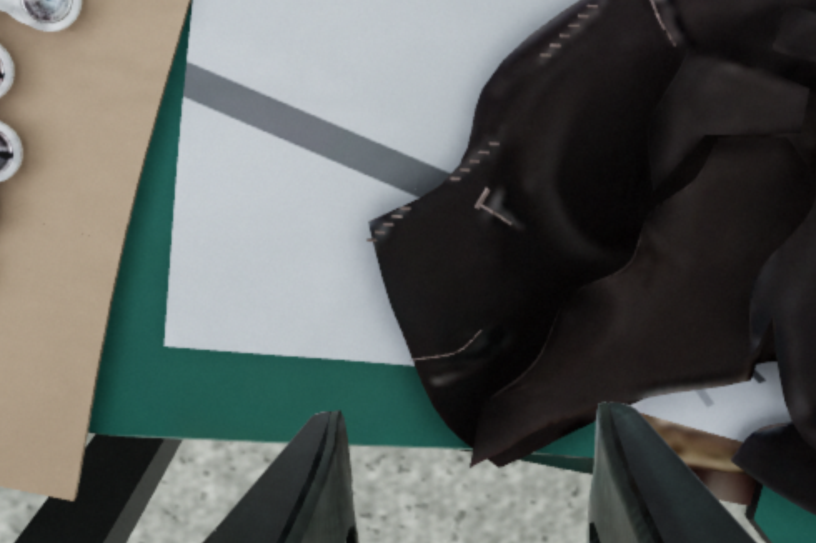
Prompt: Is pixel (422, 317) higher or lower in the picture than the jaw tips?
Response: higher

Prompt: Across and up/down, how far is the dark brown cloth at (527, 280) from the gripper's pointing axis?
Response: 0.023 m right, 0.089 m down

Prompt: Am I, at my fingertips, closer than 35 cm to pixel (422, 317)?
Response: yes

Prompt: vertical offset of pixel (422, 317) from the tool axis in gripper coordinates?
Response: 0.101 m down

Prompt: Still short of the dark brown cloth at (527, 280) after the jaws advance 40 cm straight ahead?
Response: no

